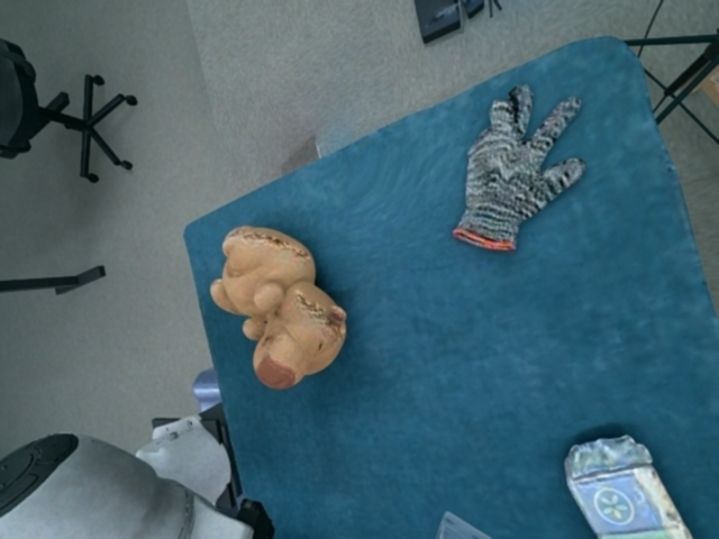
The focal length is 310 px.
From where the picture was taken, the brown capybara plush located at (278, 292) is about 39.8 centimetres away.
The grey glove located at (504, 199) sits 37.3 centimetres from the camera.
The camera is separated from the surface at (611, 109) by 33.4 centimetres.
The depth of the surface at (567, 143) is 35.2 centimetres.
